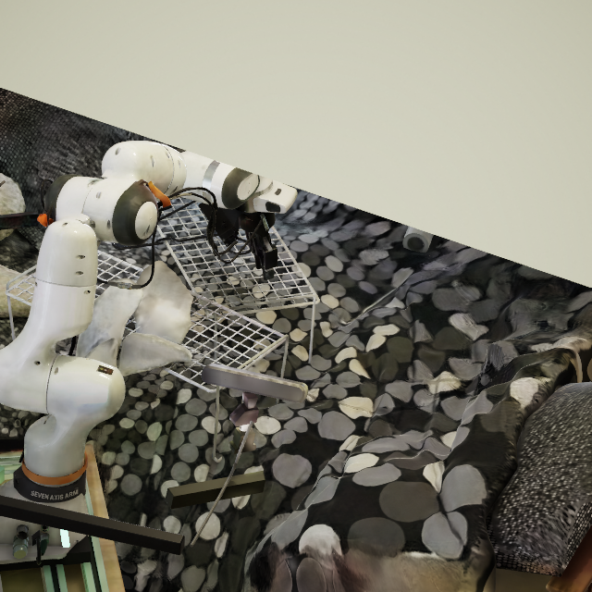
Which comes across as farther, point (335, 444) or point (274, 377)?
point (335, 444)

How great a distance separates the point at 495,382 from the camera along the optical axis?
437.2 cm

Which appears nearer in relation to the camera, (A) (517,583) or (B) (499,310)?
(A) (517,583)

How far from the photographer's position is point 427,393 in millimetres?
4444

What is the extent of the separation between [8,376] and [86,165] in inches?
48.97

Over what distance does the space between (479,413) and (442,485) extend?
0.221 m

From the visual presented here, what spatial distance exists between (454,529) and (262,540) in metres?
0.447

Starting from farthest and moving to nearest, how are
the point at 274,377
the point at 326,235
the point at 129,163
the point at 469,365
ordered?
the point at 326,235 > the point at 469,365 > the point at 129,163 > the point at 274,377

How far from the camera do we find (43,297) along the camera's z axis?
373.0 cm

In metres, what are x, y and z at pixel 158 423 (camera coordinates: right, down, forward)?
(-0.282, 0.261, 4.341)

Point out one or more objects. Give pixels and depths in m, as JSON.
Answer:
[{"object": "white wire rack", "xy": [184, 273], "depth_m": 4.531}, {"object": "wire shelf", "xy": [281, 339], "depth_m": 4.281}]

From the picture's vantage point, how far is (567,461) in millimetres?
3958

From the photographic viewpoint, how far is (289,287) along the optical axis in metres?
4.745

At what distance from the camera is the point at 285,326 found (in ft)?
15.263

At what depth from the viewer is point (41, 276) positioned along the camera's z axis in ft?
12.242

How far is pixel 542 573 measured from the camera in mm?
3774

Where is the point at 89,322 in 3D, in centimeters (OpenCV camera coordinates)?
(-36.9, 4.7, 376.5)
